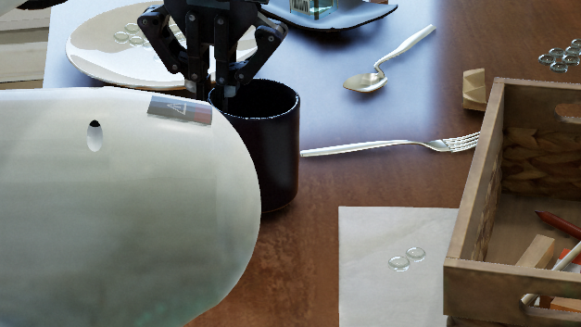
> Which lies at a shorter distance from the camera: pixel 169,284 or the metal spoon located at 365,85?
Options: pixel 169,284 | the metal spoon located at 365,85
pixel 169,284
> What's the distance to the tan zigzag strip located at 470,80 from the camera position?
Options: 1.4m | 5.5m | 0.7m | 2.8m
1.4m
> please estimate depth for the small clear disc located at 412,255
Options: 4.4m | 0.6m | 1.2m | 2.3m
1.2m
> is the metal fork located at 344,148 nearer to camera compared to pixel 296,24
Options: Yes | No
Yes
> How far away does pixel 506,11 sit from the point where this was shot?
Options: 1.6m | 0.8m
1.6m
